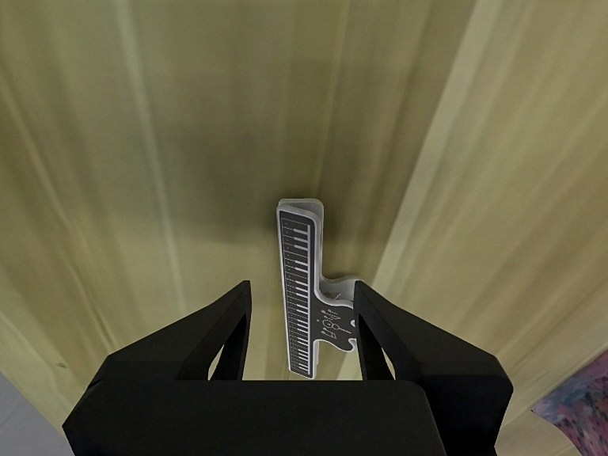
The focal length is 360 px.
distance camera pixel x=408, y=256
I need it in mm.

around 184 mm

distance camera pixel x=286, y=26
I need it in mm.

around 114 mm

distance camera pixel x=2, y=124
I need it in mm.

around 136 mm

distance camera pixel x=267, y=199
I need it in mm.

around 160 mm

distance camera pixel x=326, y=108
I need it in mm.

around 132 mm

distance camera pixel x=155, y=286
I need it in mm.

around 201 mm

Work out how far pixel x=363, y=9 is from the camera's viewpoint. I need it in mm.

around 111 mm

